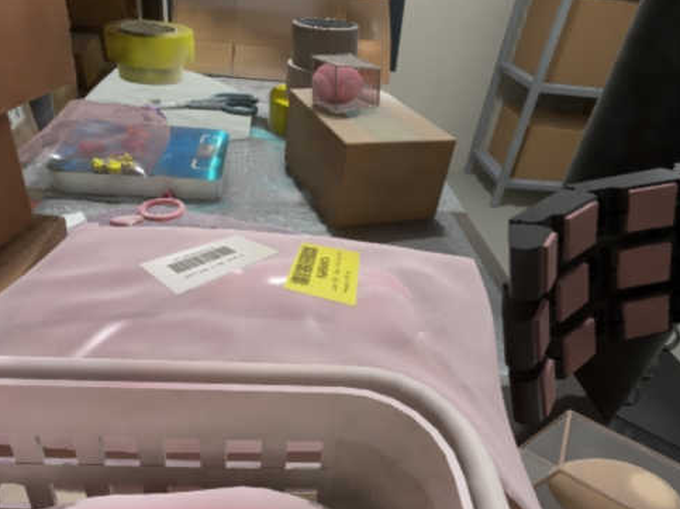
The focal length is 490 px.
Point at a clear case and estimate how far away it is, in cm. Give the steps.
Position in the image: (338, 85)
Edge pixels: (312, 85), (380, 82)
Apparent size = √((380 - 312)² + (85 - 82)²) = 68 px
Actual size ≈ 7.1 cm
Distance from the camera = focal length × actual size / apparent size = 490 × 7.1 / 68 = 51.2 cm
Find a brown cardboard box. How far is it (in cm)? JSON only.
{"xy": [370, 156], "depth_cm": 43.8}
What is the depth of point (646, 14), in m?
0.42
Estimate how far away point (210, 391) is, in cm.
9.3
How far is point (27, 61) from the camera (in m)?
0.25
